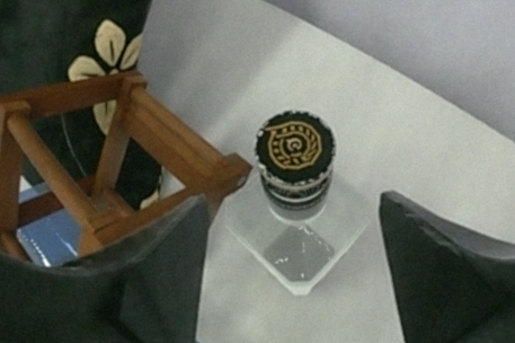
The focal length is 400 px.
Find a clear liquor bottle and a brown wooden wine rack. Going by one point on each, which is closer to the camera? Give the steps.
Clear liquor bottle: pixel (269, 229), depth ≈ 19.7 cm
Brown wooden wine rack: pixel (200, 177), depth ≈ 27.3 cm
Comparison: 19.7 < 27.3
Closer to the camera: clear liquor bottle
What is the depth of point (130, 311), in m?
0.073
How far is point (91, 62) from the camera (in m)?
0.282
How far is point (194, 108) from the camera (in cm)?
46.0
